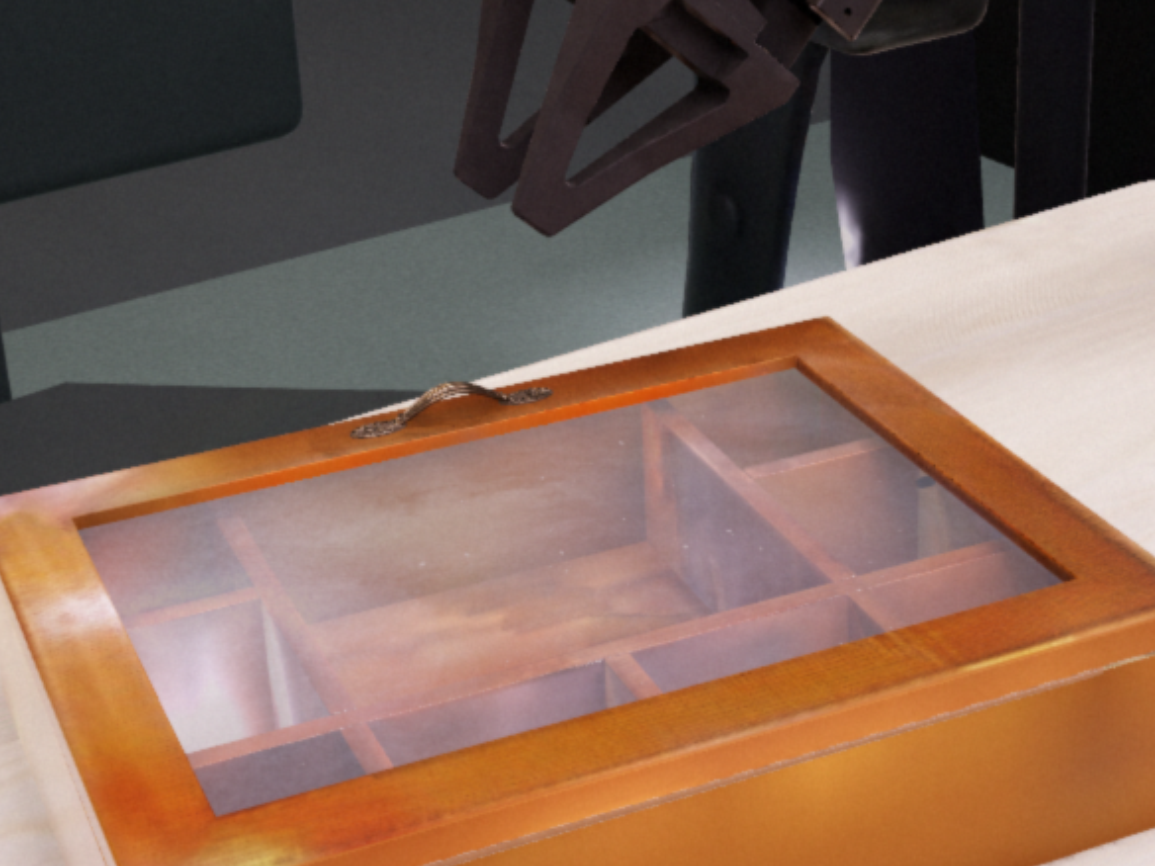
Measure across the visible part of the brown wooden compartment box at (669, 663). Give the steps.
Actual size ≈ 26.5 cm
Opposite edges: (49, 821), (1140, 545)
Size in pixels = sqrt((1140 - 49)^2 + (821 - 545)^2) = 1125 px
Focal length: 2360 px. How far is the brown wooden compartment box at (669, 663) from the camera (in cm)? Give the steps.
Depth = focal length * actual size / size in pixels = 2360 * 26.5 / 1125 = 55.6 cm
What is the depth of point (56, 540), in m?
0.604
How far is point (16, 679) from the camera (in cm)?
60.2
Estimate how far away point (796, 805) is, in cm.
52.5
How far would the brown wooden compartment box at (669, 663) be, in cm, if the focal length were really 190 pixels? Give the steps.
Depth = focal length * actual size / size in pixels = 190 * 26.5 / 1125 = 4.5 cm
